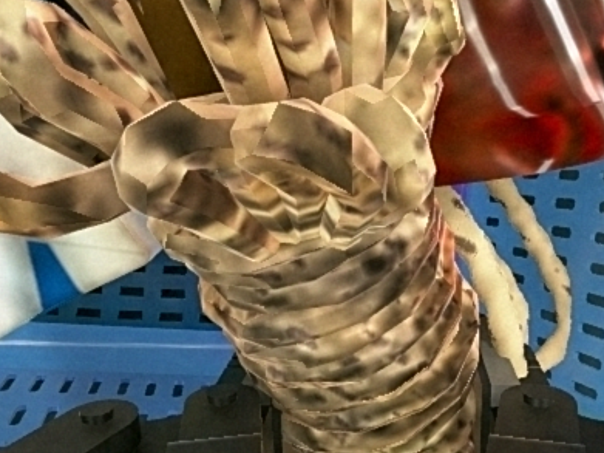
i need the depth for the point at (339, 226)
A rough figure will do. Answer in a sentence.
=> The depth is 3 in.
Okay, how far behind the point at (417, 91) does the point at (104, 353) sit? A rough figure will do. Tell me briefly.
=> Just about 5 in.
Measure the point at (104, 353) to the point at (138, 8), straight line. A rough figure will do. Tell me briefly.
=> Somewhere around 6 in.
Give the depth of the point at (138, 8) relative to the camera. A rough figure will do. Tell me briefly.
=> 3 in.
